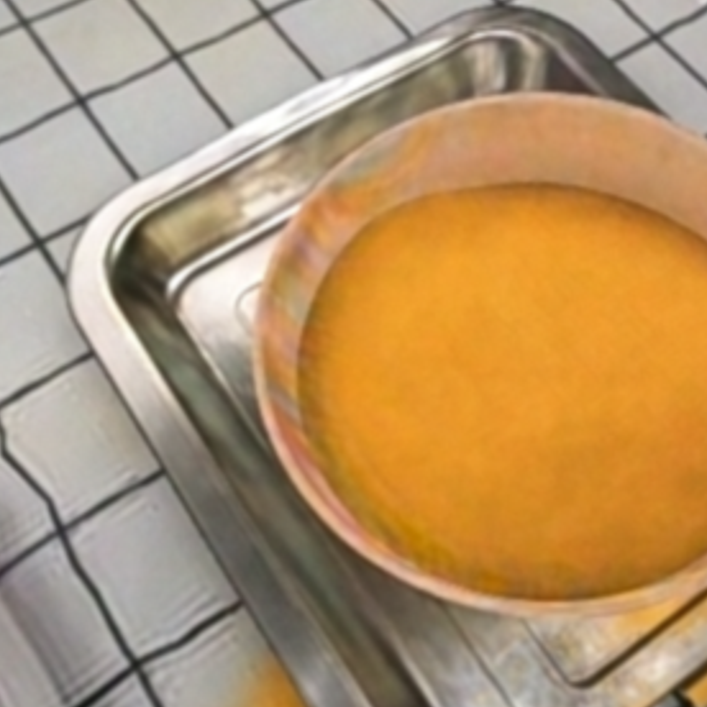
Query: Given 6.4 cm, is the spot at pixel column 416, row 234 nearer the camera than that? (Y/N)
Result: N
Query: Range to the spot at pixel column 664, row 359? A rough figure will do.
Result: Looks like 11 cm.
Query: From this vantage point, how far off is the spot at pixel column 247, row 244? A rough figure will do.
Result: The spot at pixel column 247, row 244 sits about 21 cm away.
Query: Now find how far the spot at pixel column 664, row 359 is from the spot at pixel column 493, row 265. A rough figure will do.
Result: It comes to 5 cm.
